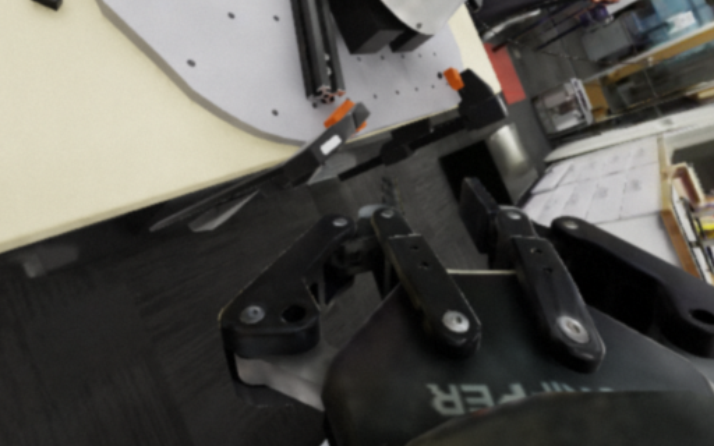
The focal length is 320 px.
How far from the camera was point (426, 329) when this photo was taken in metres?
0.077

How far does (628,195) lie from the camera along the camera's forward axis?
5.298ft

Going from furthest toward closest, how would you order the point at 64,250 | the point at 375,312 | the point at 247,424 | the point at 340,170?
1. the point at 340,170
2. the point at 247,424
3. the point at 64,250
4. the point at 375,312

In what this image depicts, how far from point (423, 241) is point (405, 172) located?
1539 millimetres

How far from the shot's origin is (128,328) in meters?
0.812

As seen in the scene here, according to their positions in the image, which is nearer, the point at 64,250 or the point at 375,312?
the point at 375,312

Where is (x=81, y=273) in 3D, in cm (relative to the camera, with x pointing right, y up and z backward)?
(-62.1, -10.3, -76.8)

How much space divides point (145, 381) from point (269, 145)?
824 mm

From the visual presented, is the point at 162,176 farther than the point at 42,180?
Yes

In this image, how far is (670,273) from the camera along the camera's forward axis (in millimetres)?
94

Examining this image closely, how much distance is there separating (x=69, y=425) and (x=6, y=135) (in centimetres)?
83.3

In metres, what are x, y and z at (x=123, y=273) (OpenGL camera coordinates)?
(-0.562, -0.110, -0.817)

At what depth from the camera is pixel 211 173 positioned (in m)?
0.216

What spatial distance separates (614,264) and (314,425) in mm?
1149

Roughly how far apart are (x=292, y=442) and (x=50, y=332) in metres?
0.668

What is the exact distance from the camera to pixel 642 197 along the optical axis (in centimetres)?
152.9

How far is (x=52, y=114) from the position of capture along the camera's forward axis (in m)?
0.168

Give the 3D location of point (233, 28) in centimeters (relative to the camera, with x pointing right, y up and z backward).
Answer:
(-9.4, 15.1, -23.0)

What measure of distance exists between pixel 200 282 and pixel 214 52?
0.823 meters

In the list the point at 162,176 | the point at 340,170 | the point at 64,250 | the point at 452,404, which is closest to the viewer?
the point at 452,404

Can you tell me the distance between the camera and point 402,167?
1.589m

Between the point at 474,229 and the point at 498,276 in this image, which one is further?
the point at 474,229

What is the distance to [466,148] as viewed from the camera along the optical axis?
5.481 ft
